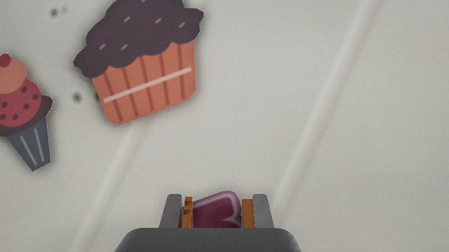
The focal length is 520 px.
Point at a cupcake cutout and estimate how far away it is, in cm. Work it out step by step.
Pixel: (157, 75)
Edges: (72, 62), (194, 62)
Apparent size = 194 - 72 = 122 px
Physical size ≈ 4.7 cm
Depth = focal length × physical size / apparent size = 520 × 4.7 / 122 = 20.0 cm
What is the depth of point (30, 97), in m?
0.197
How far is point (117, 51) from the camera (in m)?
0.195
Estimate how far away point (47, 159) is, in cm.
19.2
